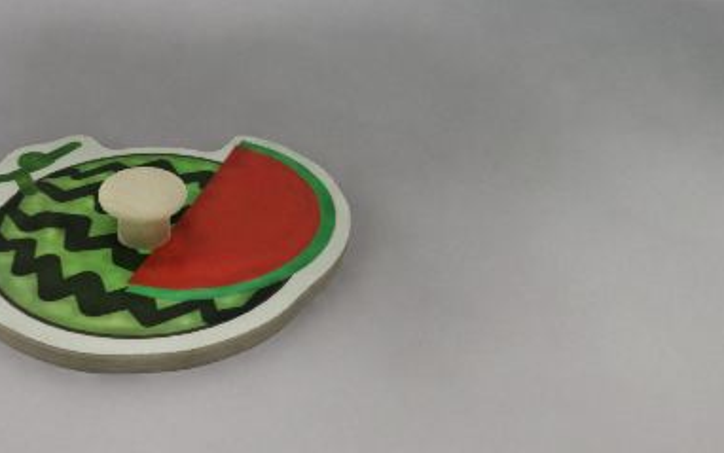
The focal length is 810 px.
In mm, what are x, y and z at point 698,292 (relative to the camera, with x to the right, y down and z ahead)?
(58, 11, 140)

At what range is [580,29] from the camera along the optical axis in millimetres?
242

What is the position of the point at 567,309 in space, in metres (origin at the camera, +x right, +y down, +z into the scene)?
(0.033, 0.013, 0.132)

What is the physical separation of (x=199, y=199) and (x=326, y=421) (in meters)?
0.049

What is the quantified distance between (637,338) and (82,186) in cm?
9.4

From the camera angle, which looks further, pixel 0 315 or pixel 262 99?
pixel 262 99

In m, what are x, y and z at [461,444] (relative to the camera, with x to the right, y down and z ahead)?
(0.013, 0.028, 0.107)

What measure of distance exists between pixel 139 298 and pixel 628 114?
130mm

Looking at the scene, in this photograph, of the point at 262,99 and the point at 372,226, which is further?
the point at 262,99

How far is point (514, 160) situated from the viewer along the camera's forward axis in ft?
0.560

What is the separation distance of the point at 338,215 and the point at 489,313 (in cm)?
3.1

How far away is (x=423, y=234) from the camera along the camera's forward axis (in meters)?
0.145

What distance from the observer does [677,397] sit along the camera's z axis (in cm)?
11.9

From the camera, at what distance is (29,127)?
0.159 m

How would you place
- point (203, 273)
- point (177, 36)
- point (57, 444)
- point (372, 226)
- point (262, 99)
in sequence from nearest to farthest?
1. point (57, 444)
2. point (203, 273)
3. point (372, 226)
4. point (262, 99)
5. point (177, 36)

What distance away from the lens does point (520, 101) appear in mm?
195

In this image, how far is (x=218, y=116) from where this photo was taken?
0.562 feet

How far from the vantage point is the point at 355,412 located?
0.109m

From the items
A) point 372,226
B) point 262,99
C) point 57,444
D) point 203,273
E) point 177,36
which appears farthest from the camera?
point 177,36

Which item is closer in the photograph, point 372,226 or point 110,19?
point 372,226

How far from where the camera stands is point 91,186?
138 millimetres

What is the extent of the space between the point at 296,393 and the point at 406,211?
1.95 inches

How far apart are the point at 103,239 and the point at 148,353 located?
26 millimetres
